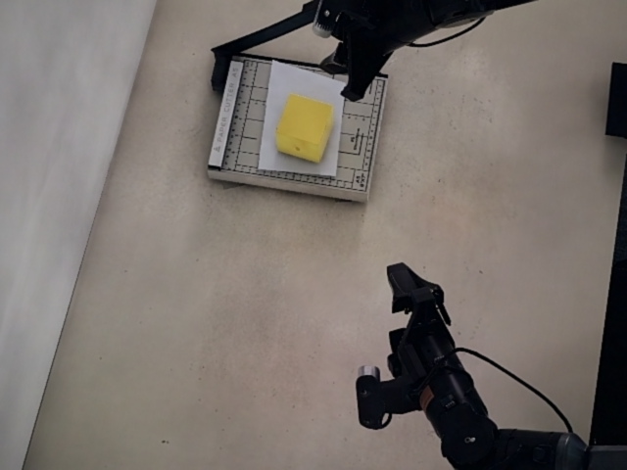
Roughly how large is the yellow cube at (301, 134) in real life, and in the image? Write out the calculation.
Real size ~ 8.2 cm
Edges: (295, 155), (313, 99)
Size in the image = sqrt((313 - 295)**2 + (155 - 99)**2) = 59 px
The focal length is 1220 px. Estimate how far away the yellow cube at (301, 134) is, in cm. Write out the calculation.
Distance from the camera = focal length * real size / size in the image = 1220 * 8.2 / 59 = 169.6 cm
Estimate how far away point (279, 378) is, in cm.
158.1
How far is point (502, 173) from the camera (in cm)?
168.0
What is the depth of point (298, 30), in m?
1.758
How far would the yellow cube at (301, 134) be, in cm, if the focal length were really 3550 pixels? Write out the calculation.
Distance from the camera = focal length * real size / size in the image = 3550 * 8.2 / 59 = 493.4 cm
